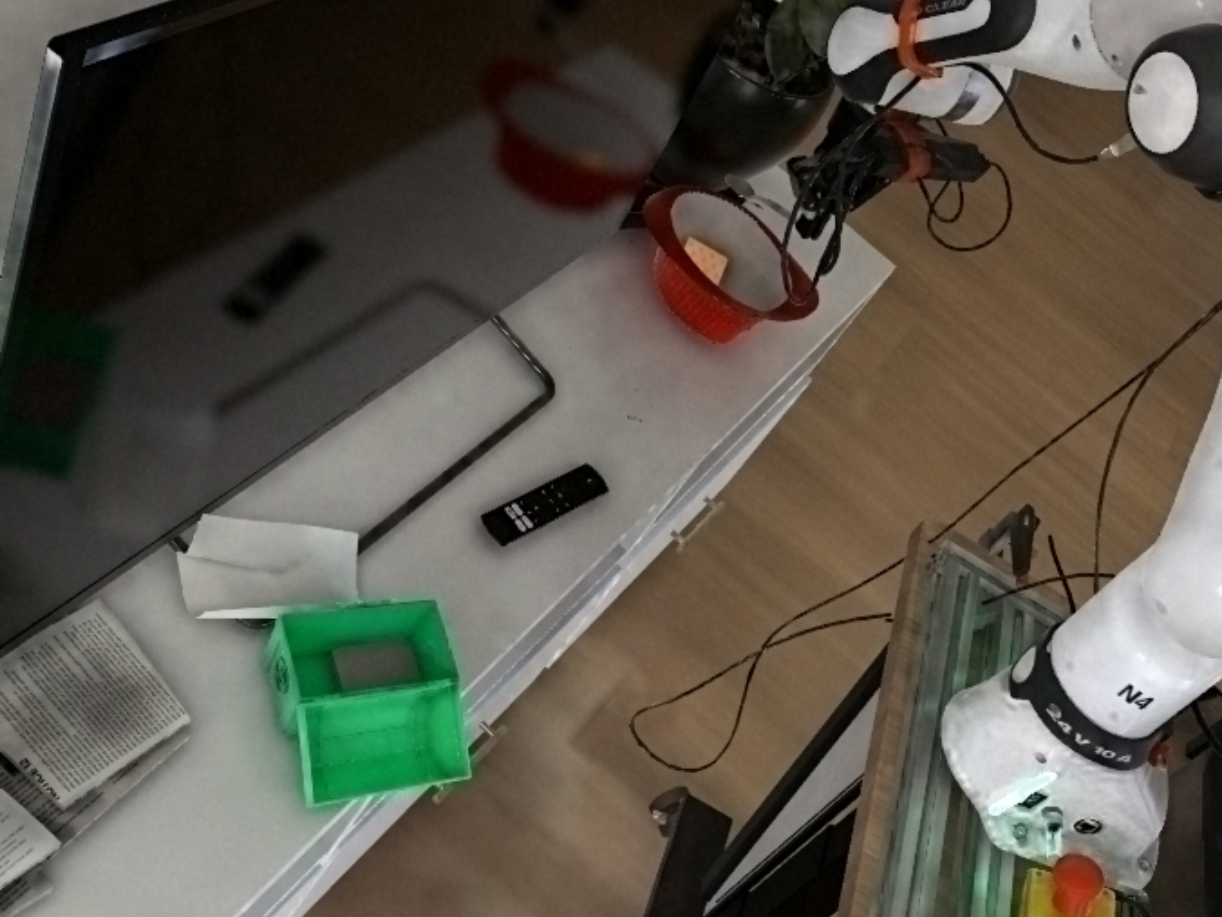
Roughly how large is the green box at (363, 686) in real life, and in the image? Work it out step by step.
Actual size: about 15.3 cm
Edge pixels: (349, 606), (383, 793)
Apparent size = sqrt((383 - 349)^2 + (793 - 606)^2) = 190 px
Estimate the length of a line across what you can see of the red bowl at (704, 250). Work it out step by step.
Actual size: about 20.1 cm
Edge pixels: (659, 191), (759, 321)
Apparent size = sqrt((759 - 659)^2 + (321 - 191)^2) = 164 px
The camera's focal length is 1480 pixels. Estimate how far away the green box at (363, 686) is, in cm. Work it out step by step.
Distance = focal length * actual size / apparent size = 1480 * 15.3 / 190 = 119.2 cm
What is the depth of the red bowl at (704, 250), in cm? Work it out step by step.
Distance = focal length * actual size / apparent size = 1480 * 20.1 / 164 = 181.4 cm
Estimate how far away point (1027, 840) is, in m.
1.25
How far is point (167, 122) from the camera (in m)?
0.79
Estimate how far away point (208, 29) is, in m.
0.76
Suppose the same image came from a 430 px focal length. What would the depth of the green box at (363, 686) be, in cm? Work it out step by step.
Distance = focal length * actual size / apparent size = 430 * 15.3 / 190 = 34.6 cm
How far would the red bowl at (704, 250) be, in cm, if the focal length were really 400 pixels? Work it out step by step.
Distance = focal length * actual size / apparent size = 400 * 20.1 / 164 = 49.0 cm
